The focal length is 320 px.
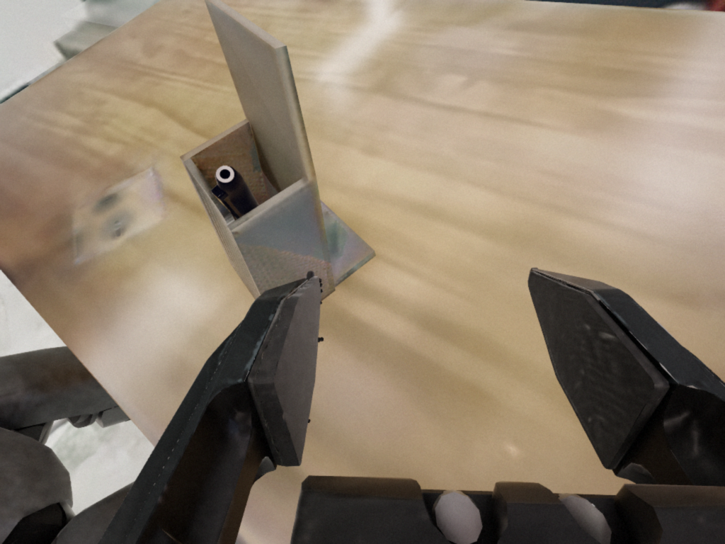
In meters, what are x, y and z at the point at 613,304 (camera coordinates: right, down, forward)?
(0.051, 0.007, 0.066)

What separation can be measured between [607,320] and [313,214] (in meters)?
0.15

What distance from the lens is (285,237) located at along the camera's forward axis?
0.18 m

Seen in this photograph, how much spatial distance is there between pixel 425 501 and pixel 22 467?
38.6 cm

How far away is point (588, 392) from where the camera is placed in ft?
0.23

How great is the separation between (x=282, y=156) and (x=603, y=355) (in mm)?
170

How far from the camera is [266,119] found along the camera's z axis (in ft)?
0.57

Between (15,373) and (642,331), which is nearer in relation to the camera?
(642,331)

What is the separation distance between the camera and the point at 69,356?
0.39 meters

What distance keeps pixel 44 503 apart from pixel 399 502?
15.06 inches

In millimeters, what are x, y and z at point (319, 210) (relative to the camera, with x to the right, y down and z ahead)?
(-24, -35, 184)

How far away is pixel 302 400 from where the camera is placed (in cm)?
7.5

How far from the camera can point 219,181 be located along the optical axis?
131mm

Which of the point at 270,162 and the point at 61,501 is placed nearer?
the point at 270,162

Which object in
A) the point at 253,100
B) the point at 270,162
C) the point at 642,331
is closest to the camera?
the point at 642,331

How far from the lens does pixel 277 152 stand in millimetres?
187

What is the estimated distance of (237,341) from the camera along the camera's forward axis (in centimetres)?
6.4

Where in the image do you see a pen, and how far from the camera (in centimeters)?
(233, 189), 13.6 centimeters
